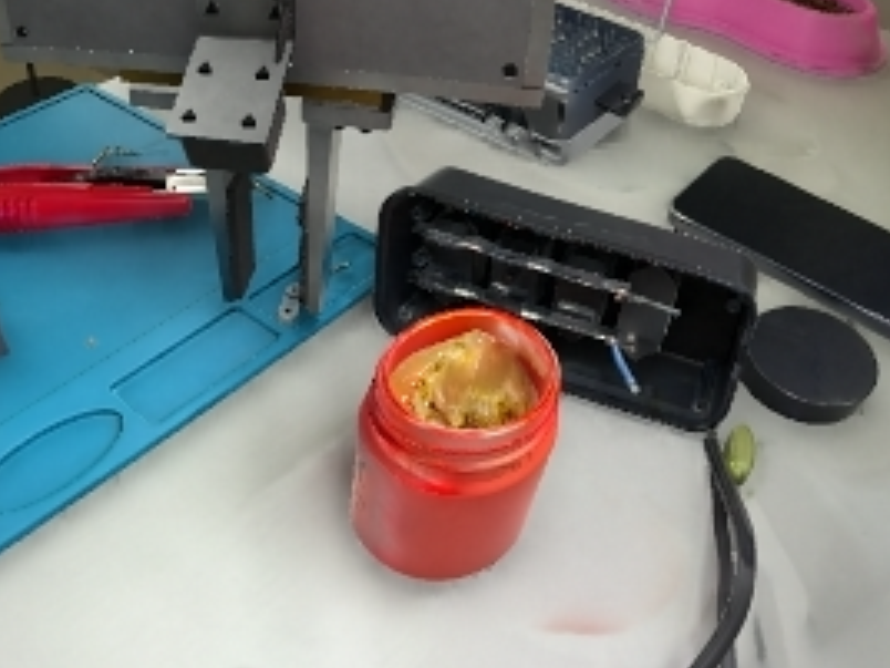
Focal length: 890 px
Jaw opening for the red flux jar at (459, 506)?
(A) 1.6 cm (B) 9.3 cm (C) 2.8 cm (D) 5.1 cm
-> D
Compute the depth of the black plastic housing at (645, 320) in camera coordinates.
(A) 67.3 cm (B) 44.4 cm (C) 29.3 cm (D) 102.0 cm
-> C
